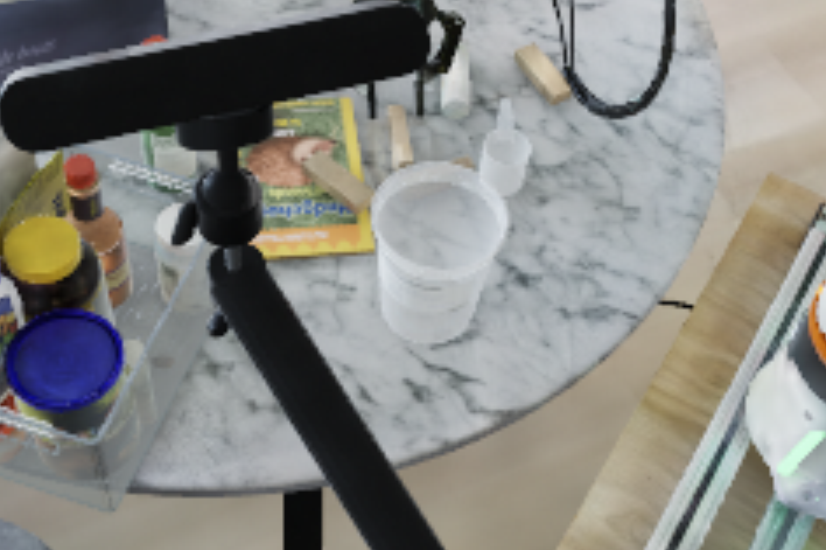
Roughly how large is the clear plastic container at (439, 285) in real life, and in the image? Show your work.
True size ~ 16.1 cm
Edge pixels: (392, 329), (461, 166)
Apparent size = sqrt((461 - 392)**2 + (329 - 166)**2) = 177 px
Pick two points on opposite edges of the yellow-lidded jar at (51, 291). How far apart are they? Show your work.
True size ~ 6.3 cm
Edge pixels: (21, 298), (104, 280)
Apparent size = sqrt((104 - 21)**2 + (298 - 280)**2) = 85 px
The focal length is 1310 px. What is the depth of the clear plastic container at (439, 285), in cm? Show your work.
Distance from the camera = focal length * true size / apparent size = 1310 * 16.1 / 177 = 119.2 cm
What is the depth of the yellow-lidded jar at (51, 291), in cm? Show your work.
Distance from the camera = focal length * true size / apparent size = 1310 * 6.3 / 85 = 97.1 cm
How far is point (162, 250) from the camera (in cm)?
110.3
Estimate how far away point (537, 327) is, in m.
1.203
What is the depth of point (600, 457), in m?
1.971
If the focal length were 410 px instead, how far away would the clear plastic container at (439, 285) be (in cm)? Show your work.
Distance from the camera = focal length * true size / apparent size = 410 * 16.1 / 177 = 37.3 cm
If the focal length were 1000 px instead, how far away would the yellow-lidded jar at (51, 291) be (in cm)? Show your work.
Distance from the camera = focal length * true size / apparent size = 1000 * 6.3 / 85 = 74.1 cm
